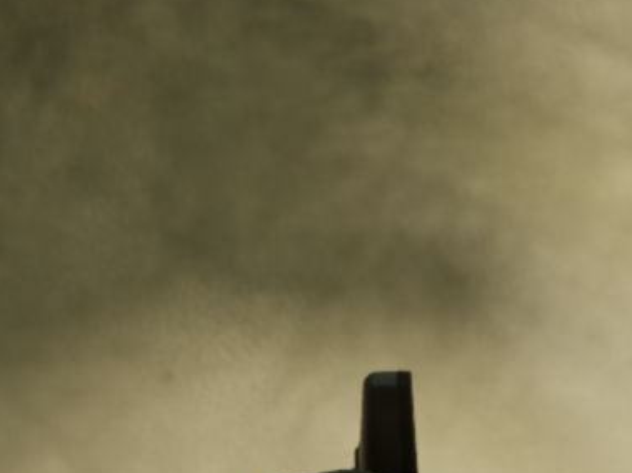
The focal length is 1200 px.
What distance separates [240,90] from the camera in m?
0.23

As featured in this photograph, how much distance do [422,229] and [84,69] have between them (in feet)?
0.24

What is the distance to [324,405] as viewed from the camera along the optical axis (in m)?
0.25

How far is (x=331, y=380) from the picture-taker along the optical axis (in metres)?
0.25

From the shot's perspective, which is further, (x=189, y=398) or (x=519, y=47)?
(x=189, y=398)

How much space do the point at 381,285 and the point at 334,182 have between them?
0.076ft

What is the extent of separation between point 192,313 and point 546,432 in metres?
0.08

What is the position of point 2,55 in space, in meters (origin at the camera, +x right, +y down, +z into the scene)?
(-0.063, -0.037, 0.249)

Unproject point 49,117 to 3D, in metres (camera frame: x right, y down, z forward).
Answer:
(-0.054, -0.024, 0.247)

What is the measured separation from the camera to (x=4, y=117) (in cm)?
25.0

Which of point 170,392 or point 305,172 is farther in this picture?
point 170,392

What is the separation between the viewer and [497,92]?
223 mm

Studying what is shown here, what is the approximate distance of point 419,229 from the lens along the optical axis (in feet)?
0.78

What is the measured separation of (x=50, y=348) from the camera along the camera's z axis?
0.853ft

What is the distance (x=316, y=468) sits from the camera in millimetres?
257

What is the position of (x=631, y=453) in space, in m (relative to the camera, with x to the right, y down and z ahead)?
(0.065, 0.045, 0.245)

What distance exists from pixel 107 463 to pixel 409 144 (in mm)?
98

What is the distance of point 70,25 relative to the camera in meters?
0.24

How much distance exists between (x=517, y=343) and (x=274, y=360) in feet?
0.17
